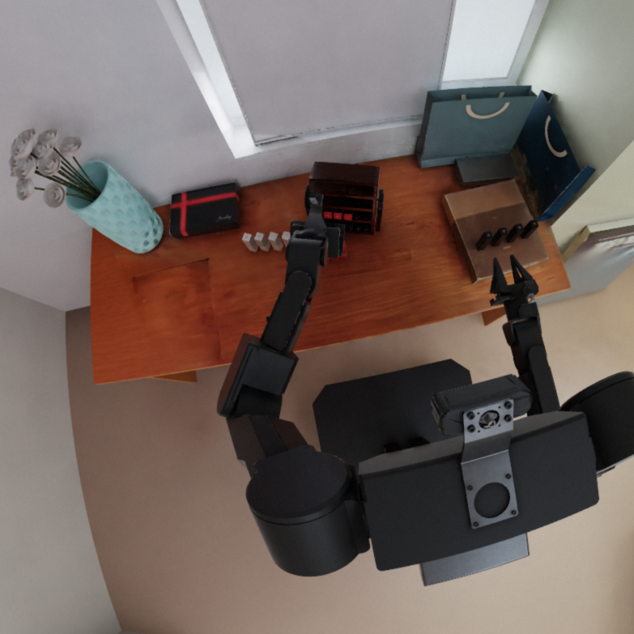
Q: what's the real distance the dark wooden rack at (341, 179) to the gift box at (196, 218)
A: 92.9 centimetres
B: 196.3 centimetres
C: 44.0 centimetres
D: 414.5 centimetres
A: C: 44.0 centimetres
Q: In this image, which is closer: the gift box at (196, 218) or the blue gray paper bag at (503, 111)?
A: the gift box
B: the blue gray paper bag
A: B: the blue gray paper bag
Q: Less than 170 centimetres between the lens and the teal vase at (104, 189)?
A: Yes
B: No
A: A: Yes
